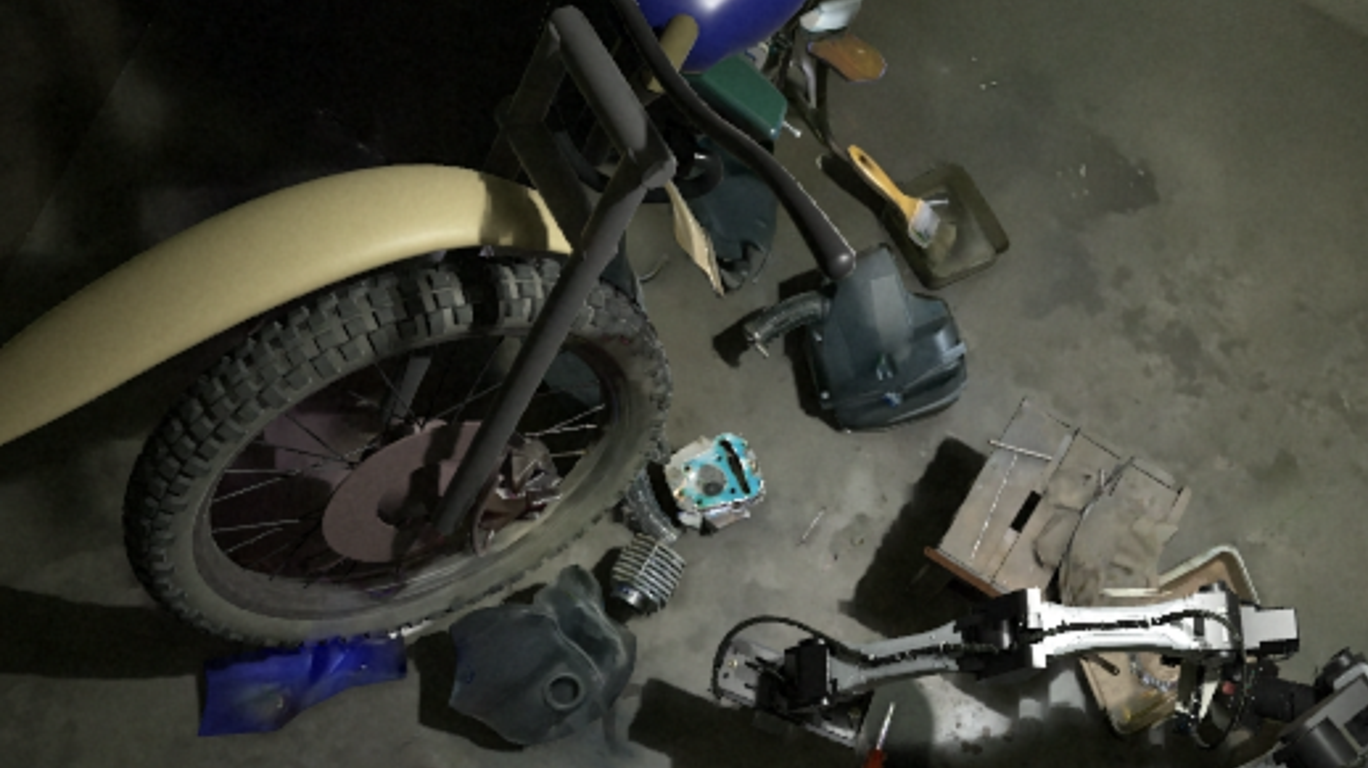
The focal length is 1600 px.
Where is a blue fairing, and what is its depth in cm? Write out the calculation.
Pixel: (273, 700)
Endpoints: (206, 699), (406, 669)
Apparent span = √((406 - 206)² + (699 - 669)²) = 202 px
True span ≈ 27.3 cm
Depth = focal length × true span / apparent span = 1600 × 27.3 / 202 = 216.2 cm
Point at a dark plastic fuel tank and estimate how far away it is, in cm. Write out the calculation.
Pixel: (571, 674)
Endpoints: (449, 707), (621, 625)
Apparent span = √((621 - 449)² + (707 - 625)²) = 191 px
True span ≈ 27.3 cm
Depth = focal length × true span / apparent span = 1600 × 27.3 / 191 = 228.7 cm
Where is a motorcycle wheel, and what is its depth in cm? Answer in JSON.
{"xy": [429, 444], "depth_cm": 193.4}
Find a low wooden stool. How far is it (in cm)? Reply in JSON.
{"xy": [1010, 560], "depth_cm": 216.8}
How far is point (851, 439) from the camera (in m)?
2.513
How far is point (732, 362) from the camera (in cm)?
250.7
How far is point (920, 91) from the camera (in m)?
2.666
